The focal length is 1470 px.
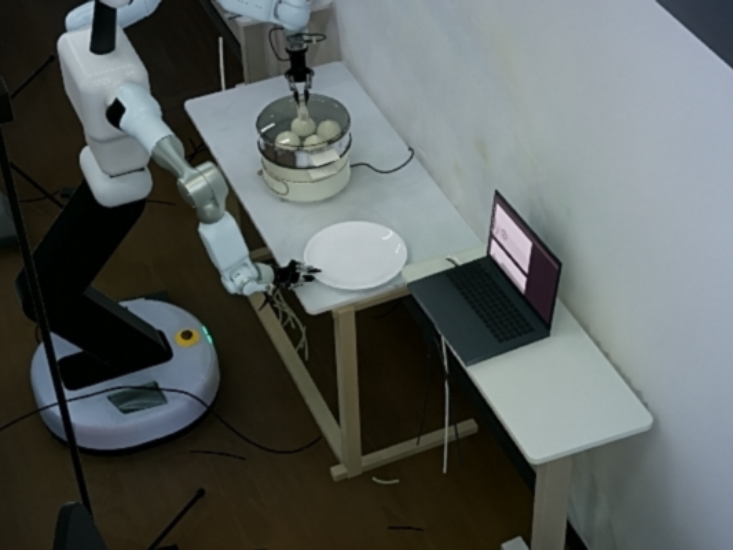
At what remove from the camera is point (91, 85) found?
4087 millimetres

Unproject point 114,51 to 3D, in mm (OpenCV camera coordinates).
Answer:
(-716, -636, 4179)

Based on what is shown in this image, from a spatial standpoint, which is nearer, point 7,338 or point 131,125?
point 131,125

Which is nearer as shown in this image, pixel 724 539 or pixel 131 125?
pixel 724 539

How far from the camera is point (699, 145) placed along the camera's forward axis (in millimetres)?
3164

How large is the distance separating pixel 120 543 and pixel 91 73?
4.928 feet

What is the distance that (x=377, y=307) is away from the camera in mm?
5404

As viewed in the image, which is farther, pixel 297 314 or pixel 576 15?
pixel 297 314

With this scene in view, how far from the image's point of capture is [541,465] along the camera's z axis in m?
4.008

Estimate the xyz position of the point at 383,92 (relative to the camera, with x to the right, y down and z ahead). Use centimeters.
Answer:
(5.6, -62.0, 498.9)

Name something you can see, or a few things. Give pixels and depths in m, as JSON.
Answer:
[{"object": "white plate", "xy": [348, 261], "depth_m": 4.433}, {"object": "electric pot", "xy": [283, 187], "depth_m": 4.633}, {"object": "electric food steamer", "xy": [312, 171], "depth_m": 4.553}, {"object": "laptop", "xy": [472, 305], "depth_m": 4.012}]

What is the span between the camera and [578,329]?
396.2 centimetres

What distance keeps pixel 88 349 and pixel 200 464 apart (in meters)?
0.525

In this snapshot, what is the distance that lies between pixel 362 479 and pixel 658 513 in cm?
118.8

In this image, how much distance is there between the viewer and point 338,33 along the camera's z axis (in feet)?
17.215

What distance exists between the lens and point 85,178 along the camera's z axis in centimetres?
449.6

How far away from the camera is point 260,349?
5.255 metres

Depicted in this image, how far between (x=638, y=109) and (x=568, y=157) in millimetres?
437
